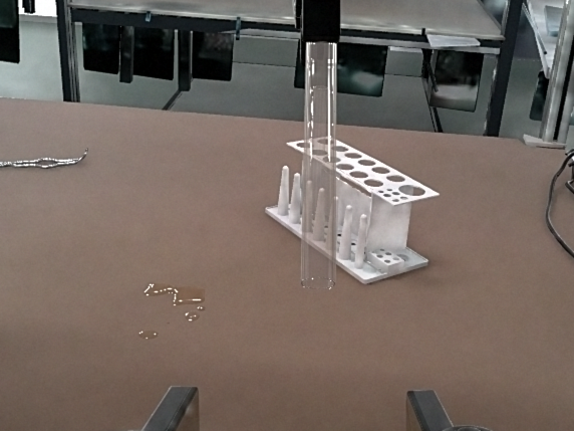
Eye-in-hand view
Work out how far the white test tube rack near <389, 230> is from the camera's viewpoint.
It's about 928 mm away.
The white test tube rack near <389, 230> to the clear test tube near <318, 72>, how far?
Around 519 mm, point to point.
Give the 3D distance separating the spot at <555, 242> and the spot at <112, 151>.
Approximately 685 mm.
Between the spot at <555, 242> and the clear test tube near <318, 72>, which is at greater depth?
That would be the spot at <555, 242>.
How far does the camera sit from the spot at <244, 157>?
1233 mm from the camera.
